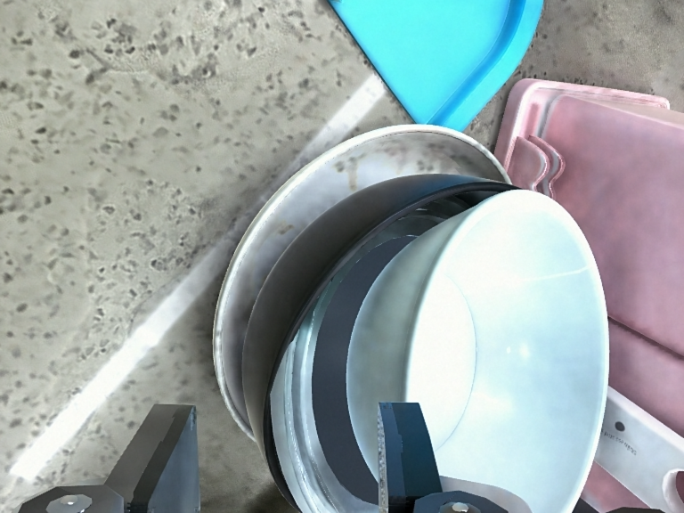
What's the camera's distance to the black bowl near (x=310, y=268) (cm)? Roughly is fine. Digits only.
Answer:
27
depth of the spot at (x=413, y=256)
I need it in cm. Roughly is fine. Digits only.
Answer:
27
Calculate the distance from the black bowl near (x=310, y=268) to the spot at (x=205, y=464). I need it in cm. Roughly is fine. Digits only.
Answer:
15
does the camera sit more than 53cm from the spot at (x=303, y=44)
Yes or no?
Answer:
No.
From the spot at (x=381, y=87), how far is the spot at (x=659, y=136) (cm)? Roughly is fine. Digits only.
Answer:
13
